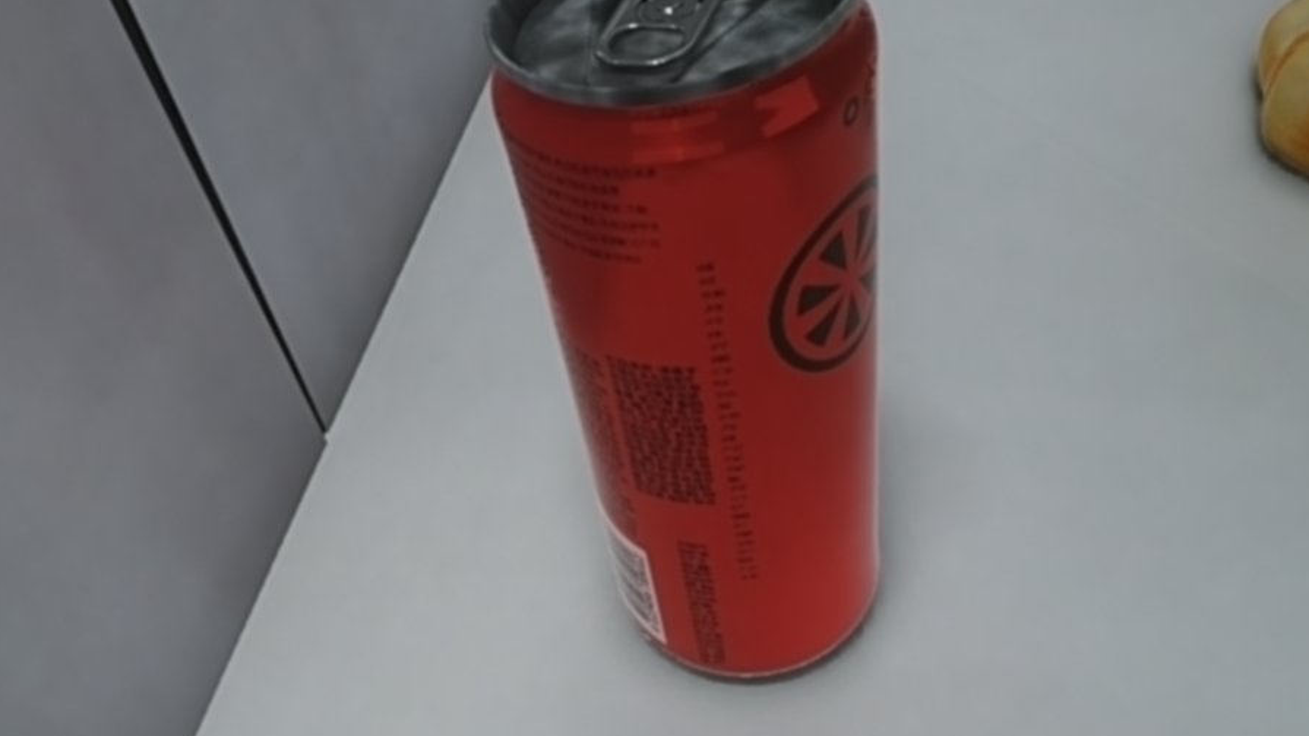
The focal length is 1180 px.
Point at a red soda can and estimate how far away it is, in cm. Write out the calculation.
Pixel: (736, 425)
Opposite edges: (554, 326), (879, 252)
Apparent size = √((879 - 554)² + (326 - 252)²) = 333 px
Real size ≈ 5.3 cm
Depth = focal length × real size / apparent size = 1180 × 5.3 / 333 = 18.8 cm
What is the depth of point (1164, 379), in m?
0.284
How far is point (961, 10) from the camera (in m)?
0.412
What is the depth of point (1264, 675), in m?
0.230
